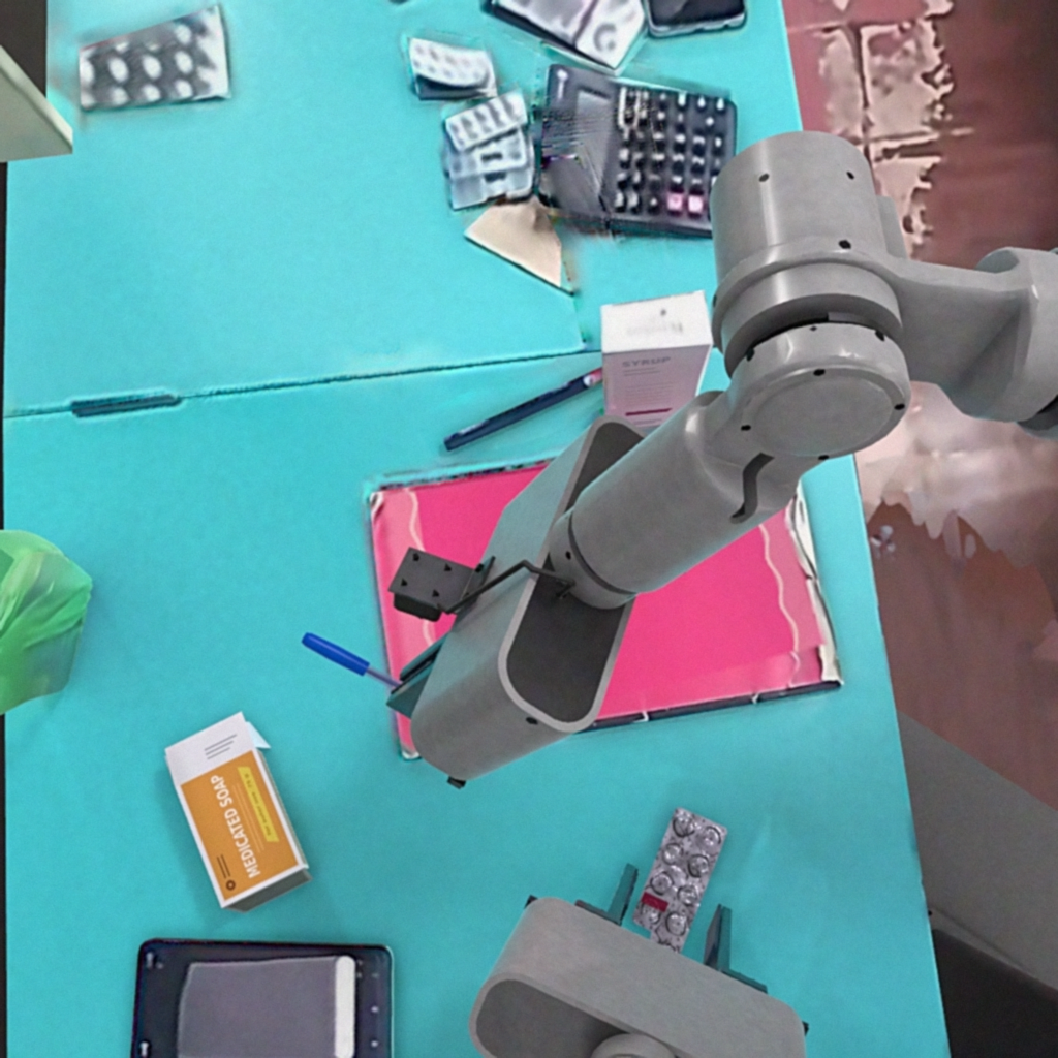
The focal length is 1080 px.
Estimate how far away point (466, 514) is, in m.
0.755
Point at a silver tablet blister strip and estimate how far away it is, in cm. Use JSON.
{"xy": [694, 862], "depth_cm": 69.4}
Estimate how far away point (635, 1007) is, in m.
0.513
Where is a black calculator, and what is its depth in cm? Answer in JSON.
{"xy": [587, 144], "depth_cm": 79.5}
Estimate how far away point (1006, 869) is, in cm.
141.7
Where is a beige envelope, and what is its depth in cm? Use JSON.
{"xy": [514, 229], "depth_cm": 80.2}
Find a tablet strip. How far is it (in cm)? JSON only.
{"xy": [186, 68], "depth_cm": 85.0}
